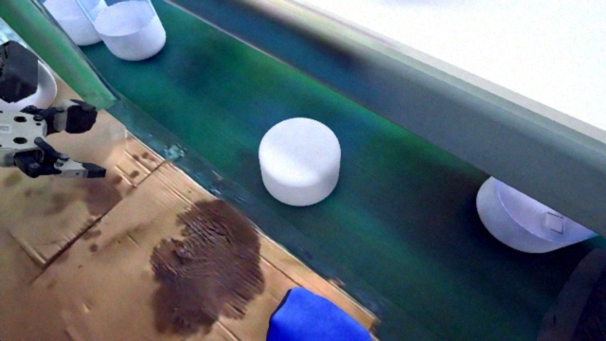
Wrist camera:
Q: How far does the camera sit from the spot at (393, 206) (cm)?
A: Approximately 54.3 cm.
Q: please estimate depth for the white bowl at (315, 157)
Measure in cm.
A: Approximately 49.8 cm.
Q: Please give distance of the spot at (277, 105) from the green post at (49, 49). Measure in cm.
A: Approximately 44.5 cm.
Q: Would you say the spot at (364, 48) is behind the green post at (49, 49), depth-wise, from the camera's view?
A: Nope.
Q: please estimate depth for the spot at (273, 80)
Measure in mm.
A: Approximately 715 mm.
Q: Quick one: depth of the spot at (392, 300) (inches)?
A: Approximately 18.2 in.
